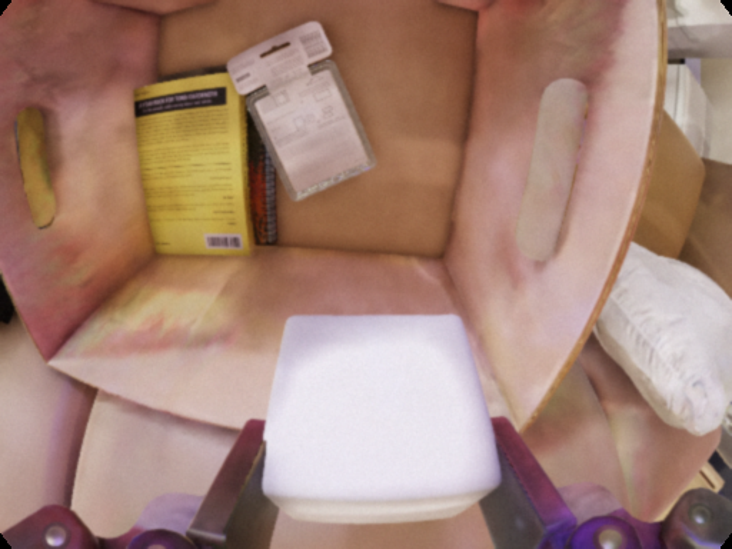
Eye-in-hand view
<question>Quick one: depth of the blister pack located at <288, 119>? (Unit: cm) A rough figure will do.</question>
<answer>27 cm</answer>
<question>Can you estimate how far the white rounded block located at <368, 379> is from the blister pack located at <288, 119>? (Unit: cm) A rough figure will do.</question>
<answer>27 cm</answer>
<question>Determine whether point <149, 233> or point <382, 375> is closer to the camera.</question>
<answer>point <382, 375></answer>
<question>is the camera less than 11 cm away from the white rounded block located at <368, 379></question>
<answer>yes</answer>
